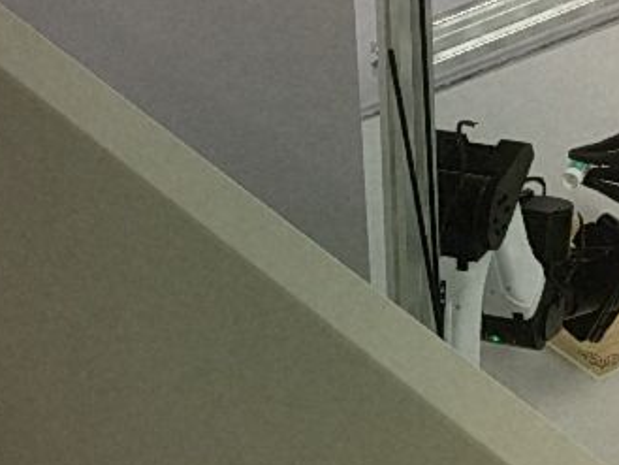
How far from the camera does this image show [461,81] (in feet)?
13.667

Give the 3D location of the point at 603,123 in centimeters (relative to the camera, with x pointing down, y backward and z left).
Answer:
(-12.0, -403.2, -32.4)

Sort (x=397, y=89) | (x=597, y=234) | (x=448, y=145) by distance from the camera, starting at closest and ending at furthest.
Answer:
1. (x=397, y=89)
2. (x=448, y=145)
3. (x=597, y=234)

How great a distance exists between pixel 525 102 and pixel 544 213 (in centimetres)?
68.4

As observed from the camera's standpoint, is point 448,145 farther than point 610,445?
No

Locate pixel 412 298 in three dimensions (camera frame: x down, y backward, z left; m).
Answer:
(0.049, -2.711, -0.077)

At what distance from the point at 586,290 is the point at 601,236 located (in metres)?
0.060

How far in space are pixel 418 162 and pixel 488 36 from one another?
0.397 feet

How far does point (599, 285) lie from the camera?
3.500m

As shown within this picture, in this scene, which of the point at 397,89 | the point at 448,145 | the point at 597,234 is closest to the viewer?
the point at 397,89

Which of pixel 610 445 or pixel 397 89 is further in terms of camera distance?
pixel 610 445

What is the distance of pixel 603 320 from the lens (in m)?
3.534

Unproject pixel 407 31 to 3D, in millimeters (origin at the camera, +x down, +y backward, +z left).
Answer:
(-142, -2590, -69)

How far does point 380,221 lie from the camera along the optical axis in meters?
3.890

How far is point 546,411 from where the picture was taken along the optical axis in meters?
3.582

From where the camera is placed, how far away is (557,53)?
4167 millimetres

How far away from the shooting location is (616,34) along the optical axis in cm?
419.5

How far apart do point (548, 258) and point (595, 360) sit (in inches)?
9.73

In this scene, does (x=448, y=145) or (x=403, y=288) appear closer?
(x=403, y=288)

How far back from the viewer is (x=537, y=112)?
4.061m

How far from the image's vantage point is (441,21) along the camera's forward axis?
8.861 ft

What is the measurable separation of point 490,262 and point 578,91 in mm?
838

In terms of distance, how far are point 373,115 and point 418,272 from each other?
56.42 inches
